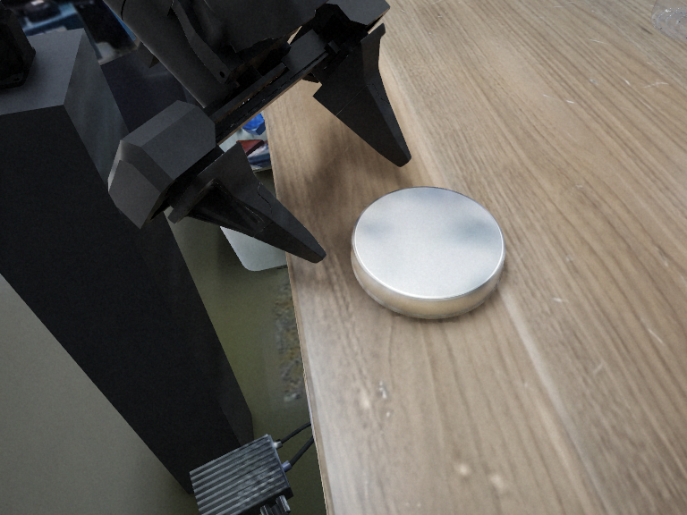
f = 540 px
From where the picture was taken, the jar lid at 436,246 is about 0.28 meters away.
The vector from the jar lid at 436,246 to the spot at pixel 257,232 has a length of 0.09 meters.
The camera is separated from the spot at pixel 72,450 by 1.15 meters.
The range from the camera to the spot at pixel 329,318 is 0.28 meters.
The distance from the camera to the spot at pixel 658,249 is 0.29 meters.
